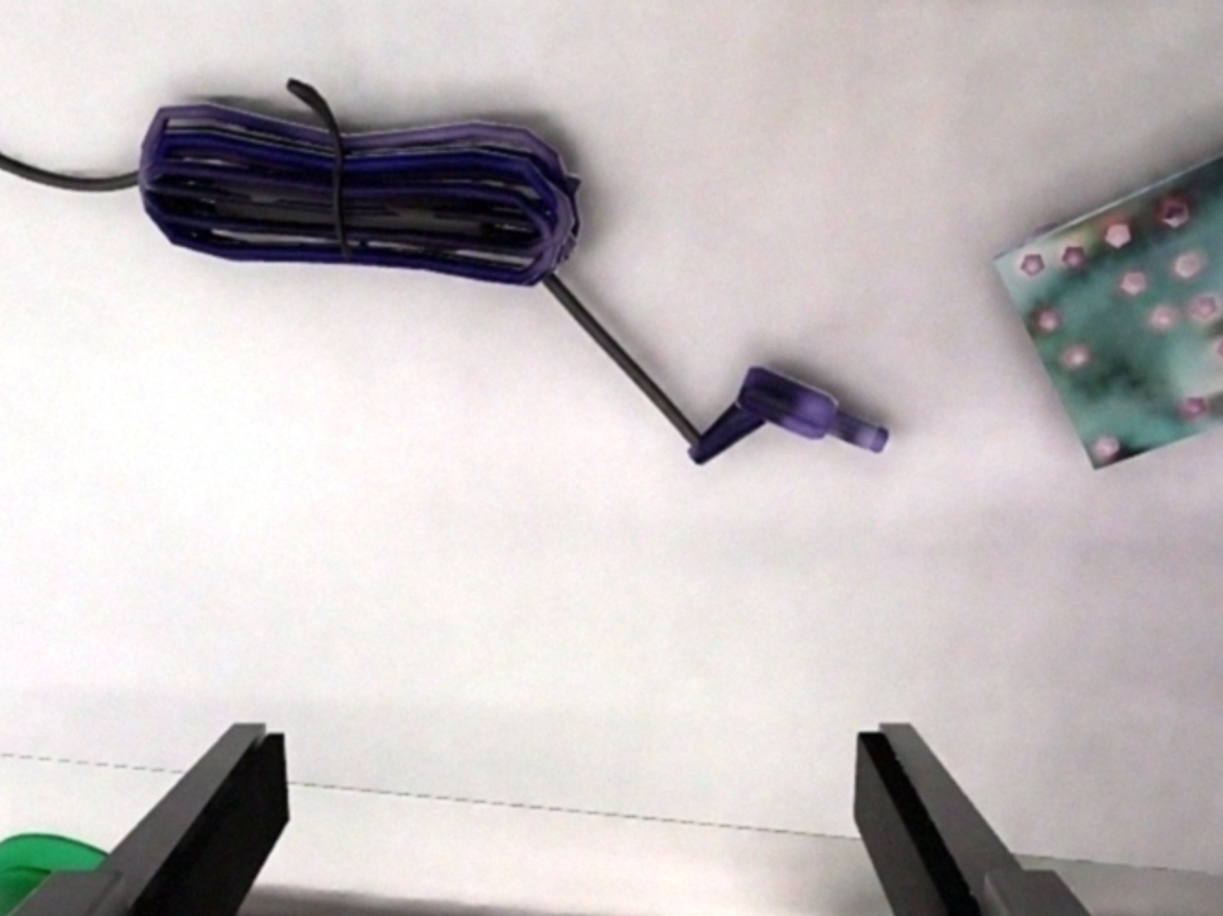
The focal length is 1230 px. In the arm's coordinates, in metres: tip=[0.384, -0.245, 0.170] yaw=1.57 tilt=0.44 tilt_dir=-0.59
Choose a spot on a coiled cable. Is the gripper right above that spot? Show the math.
Coiled cable: at (285, 177)
Going straight down, the gripper lands at: (719, 409)
Offset right in the image ≈ -0.081 m
Offset up in the image ≈ 0.043 m
Image right, in the arm's axes = (cos(yaw), sin(yaw)) = (cos(1.57), sin(1.57)) = (0.001, 1.000)
Image up, in the arm's axes = (-sin(yaw), cos(yaw)) = (-1.000, 0.001)
Move = offset right × image right + offset up × image up = -0.081 × (0.001, 1.000) + 0.043 × (-1.000, 0.001) = (-0.043, -0.081) m
New position = tip + move = (0.384, -0.245) + (-0.043, -0.081) = (0.341, -0.326) m
Length of the move = √((-0.043)² + (-0.081)²) = 0.092 m
Lined up (within 0.02 m)? 0.092 ≥ 0.02, so no
